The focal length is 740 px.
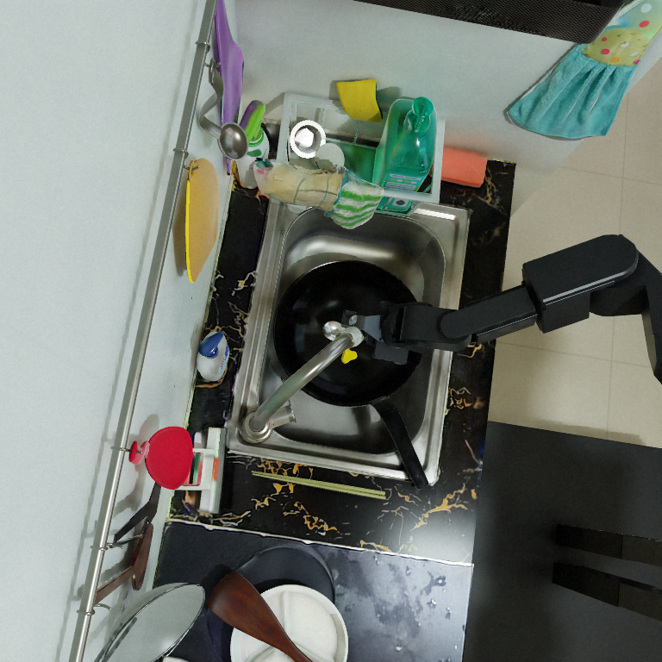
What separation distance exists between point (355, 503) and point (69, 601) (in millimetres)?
699

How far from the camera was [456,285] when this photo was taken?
4.624 feet

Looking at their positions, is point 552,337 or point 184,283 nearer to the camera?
point 184,283

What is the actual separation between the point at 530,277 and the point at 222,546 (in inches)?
27.24

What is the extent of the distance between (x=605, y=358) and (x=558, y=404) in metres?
0.21

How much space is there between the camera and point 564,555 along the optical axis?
6.083 ft

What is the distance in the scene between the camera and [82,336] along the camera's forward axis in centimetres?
58.6

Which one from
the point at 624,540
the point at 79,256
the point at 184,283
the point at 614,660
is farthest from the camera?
the point at 614,660

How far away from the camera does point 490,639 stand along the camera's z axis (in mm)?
1800

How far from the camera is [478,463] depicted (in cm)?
135.4

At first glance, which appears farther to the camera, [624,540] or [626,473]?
[626,473]

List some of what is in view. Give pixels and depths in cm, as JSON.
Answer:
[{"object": "steel tap", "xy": [260, 420], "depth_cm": 109.6}, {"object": "small steel ladle", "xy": [231, 138], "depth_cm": 100.5}]

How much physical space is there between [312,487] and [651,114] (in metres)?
1.81

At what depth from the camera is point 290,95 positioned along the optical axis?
132.8 centimetres

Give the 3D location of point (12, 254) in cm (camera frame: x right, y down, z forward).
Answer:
(-18.0, -4.3, 41.8)

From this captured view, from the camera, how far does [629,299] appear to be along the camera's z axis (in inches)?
45.13

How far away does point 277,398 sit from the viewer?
103.3 cm

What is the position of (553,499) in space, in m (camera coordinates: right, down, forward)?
(0.567, 0.428, 1.879)
